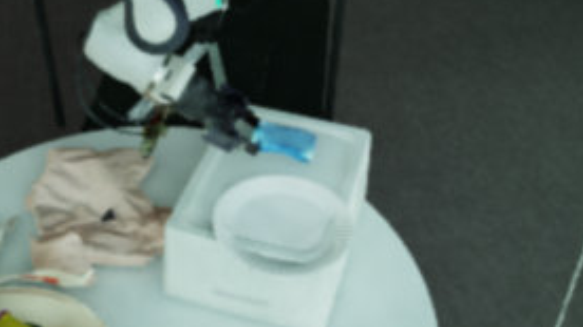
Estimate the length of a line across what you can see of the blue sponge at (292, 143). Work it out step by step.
Actual size ≈ 11.1 cm
Edge pixels: (253, 133), (314, 149)
Size in the image = √((314 − 253)² + (149 − 133)²) = 63 px
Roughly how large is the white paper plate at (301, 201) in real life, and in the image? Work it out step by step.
Actual size ≈ 22.6 cm
Edge pixels: (213, 226), (354, 226)
Size in the image = 354 − 213 = 141 px
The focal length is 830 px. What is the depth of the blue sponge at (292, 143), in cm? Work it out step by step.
Depth = focal length × actual size / size in the image = 830 × 11.1 / 63 = 146.2 cm
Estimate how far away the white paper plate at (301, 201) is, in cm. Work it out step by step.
Depth = focal length × actual size / size in the image = 830 × 22.6 / 141 = 133.0 cm
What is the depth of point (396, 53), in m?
3.29
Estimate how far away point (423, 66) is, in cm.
322.8
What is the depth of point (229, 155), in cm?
146.4
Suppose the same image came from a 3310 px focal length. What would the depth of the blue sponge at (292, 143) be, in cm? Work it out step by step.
Depth = focal length × actual size / size in the image = 3310 × 11.1 / 63 = 583.2 cm
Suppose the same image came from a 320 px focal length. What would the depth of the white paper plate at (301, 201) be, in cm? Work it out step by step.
Depth = focal length × actual size / size in the image = 320 × 22.6 / 141 = 51.3 cm
